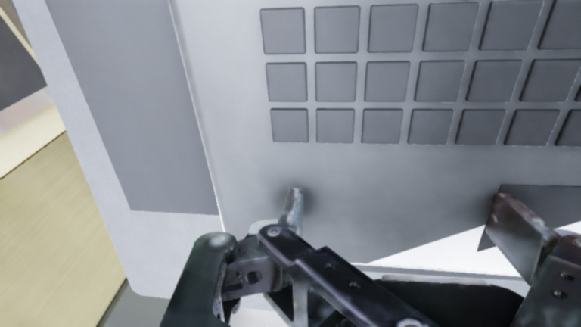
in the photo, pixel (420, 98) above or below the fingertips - above
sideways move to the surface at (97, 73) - left: 153 millimetres
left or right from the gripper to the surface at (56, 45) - left
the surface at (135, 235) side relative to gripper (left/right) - left
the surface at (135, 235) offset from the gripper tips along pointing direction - 155 millimetres
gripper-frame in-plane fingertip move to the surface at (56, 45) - left: 248 millimetres / up: 69 millimetres
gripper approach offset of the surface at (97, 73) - 11 millimetres
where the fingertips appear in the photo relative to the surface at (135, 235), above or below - above
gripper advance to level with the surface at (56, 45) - 104 millimetres
